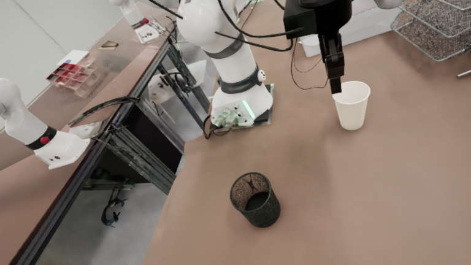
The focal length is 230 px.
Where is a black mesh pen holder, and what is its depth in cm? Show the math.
Location: (255, 207)
Endpoints: (237, 179), (277, 219)
Span in the image = √((277 - 237)² + (219 - 179)²) = 57 px
True span ≈ 12.4 cm
Depth = focal length × true span / span in the image = 230 × 12.4 / 57 = 50.0 cm
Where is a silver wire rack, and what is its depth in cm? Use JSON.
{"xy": [449, 5], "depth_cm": 50.0}
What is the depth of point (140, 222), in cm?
161.2
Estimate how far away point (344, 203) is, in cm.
47.1
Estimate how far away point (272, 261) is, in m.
0.45
